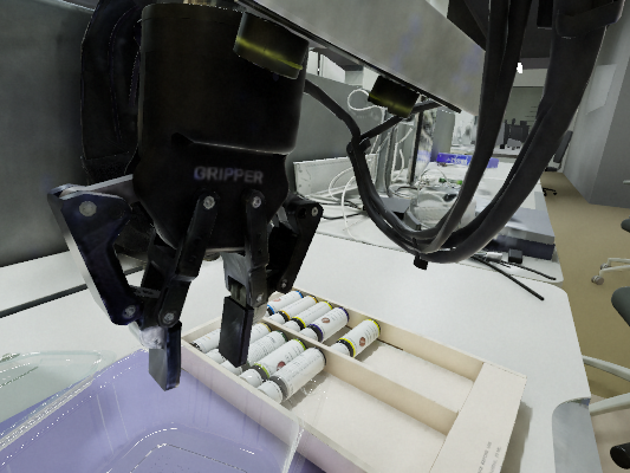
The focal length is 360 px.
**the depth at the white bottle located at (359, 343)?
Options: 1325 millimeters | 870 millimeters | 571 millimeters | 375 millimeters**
375 millimeters

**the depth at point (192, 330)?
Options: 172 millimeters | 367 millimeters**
367 millimeters

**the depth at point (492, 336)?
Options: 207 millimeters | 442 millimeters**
442 millimeters

